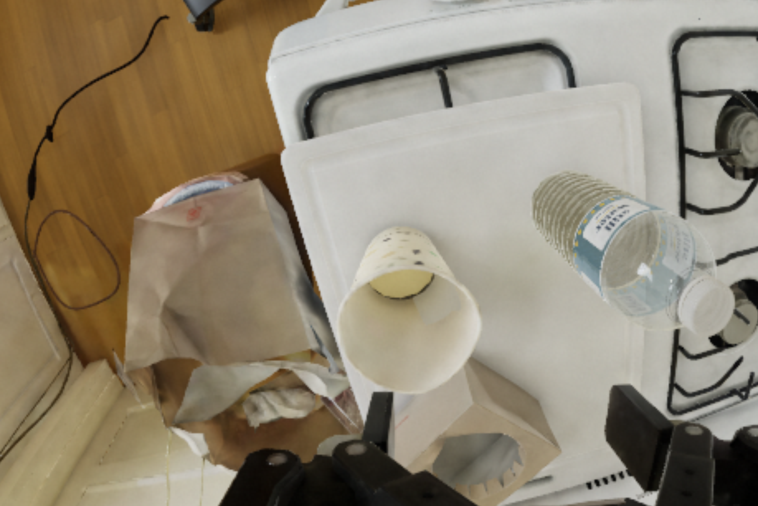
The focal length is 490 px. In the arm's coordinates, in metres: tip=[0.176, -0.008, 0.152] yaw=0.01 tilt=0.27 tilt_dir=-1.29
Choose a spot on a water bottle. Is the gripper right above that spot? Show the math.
Water bottle: at (630, 243)
Spot straight below the gripper: (429, 213)
Gap right in the image ≈ 0.085 m
Gap up in the image ≈ 0.031 m (measured parallel to the ground, though from here the point appears below the landing spot)
Image right, in the arm's axes = (cos(yaw), sin(yaw)) = (cos(0.01), sin(0.01)) = (1.000, 0.010)
Image up, in the arm's axes = (-sin(yaw), cos(yaw)) = (-0.010, 1.000)
Move = gap right * image right + gap up * image up = 0.085 * (1.000, 0.010) + 0.031 * (-0.010, 1.000) = (0.085, 0.032) m
Goal = tip + move = (0.176, -0.008) + (0.085, 0.032) = (0.261, 0.024) m
Distance to move = sqrt(0.085^2 + 0.032^2) = 0.091 m
Lined up (within 0.02 m)? 0.091 >= 0.02, so no
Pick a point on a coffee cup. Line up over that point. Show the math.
Coffee cup: at (398, 343)
Spot straight below the gripper: (429, 213)
Gap right in the image ≈ -0.028 m
Gap up in the image ≈ -0.077 m
Image right, in the arm's axes = (cos(yaw), sin(yaw)) = (cos(0.01), sin(0.01)) = (1.000, 0.010)
Image up, in the arm's axes = (-sin(yaw), cos(yaw)) = (-0.010, 1.000)
Move = gap right * image right + gap up * image up = -0.028 * (1.000, 0.010) + (-0.077) * (-0.010, 1.000) = (-0.027, -0.077) m
Goal = tip + move = (0.176, -0.008) + (-0.027, -0.077) = (0.149, -0.085) m
Distance to move = sqrt((-0.027)^2 + (-0.077)^2) = 0.082 m
Lined up before moving (within 0.02 m)? 0.082 >= 0.02, so no
